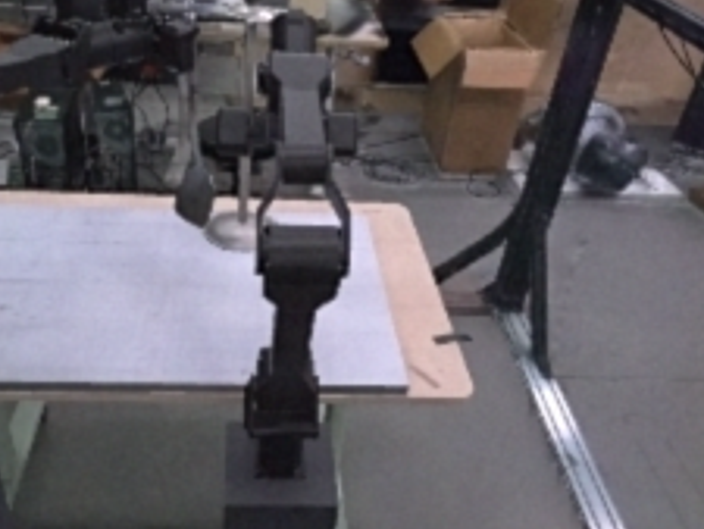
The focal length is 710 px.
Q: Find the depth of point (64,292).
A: 1.12 m
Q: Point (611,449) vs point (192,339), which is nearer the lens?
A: Point (192,339)
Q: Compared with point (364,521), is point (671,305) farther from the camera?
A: Yes
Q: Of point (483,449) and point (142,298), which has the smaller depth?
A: Point (142,298)
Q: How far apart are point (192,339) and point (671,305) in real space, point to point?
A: 1.95 m
